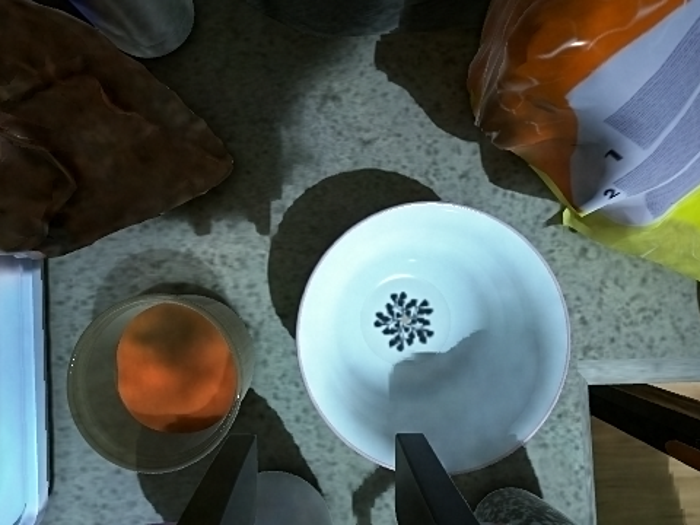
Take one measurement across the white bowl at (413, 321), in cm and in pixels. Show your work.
Actual size ≈ 14.8 cm
Opposite edges: (296, 338), (569, 338)
Apparent size = 569 - 296 = 273 px
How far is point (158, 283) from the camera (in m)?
0.23
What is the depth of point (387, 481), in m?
0.23
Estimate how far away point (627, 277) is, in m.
0.23
